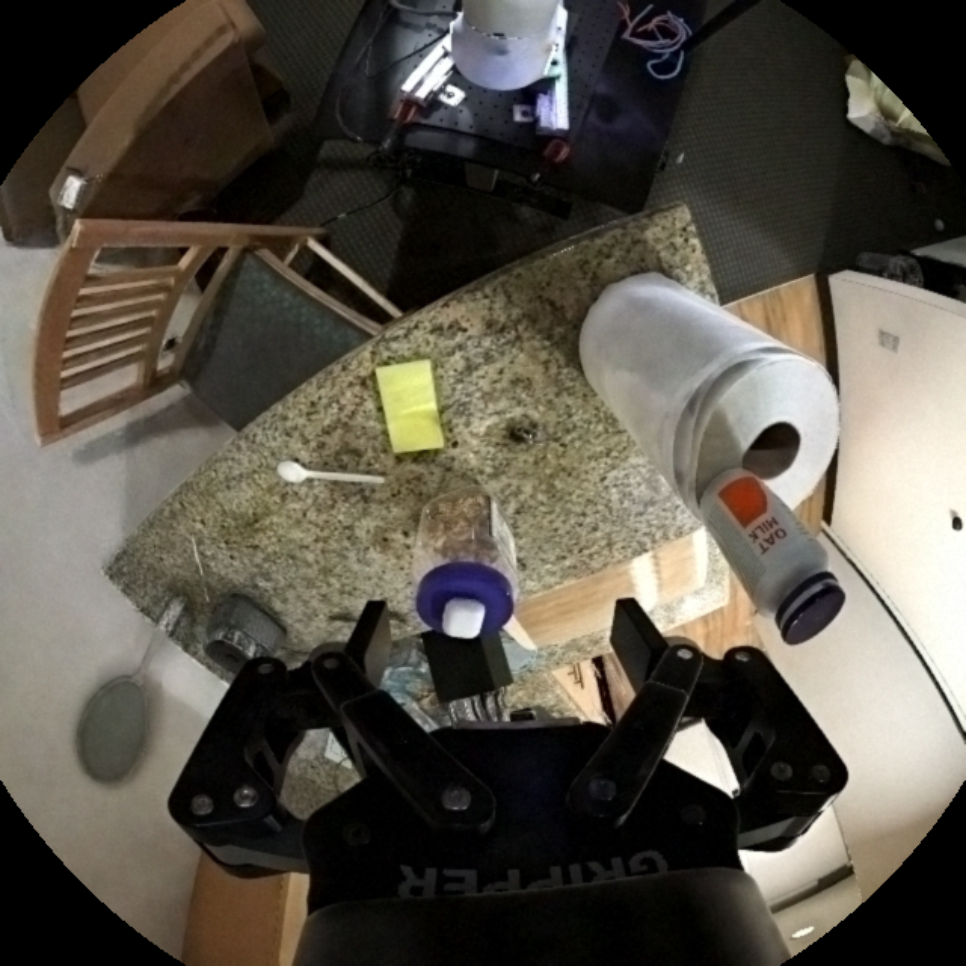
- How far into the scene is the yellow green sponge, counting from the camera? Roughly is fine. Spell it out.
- Forty-six centimetres.
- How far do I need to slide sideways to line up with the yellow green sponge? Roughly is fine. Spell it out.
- Eight centimetres left.
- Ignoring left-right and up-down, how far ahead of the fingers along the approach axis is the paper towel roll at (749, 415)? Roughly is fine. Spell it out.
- Five centimetres.
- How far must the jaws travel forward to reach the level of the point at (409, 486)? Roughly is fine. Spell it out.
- Thirty-nine centimetres.
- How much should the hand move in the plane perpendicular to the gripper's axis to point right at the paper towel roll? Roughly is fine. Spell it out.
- Fifteen centimetres right / eight centimetres up.
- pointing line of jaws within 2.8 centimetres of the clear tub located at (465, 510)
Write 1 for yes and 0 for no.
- 0
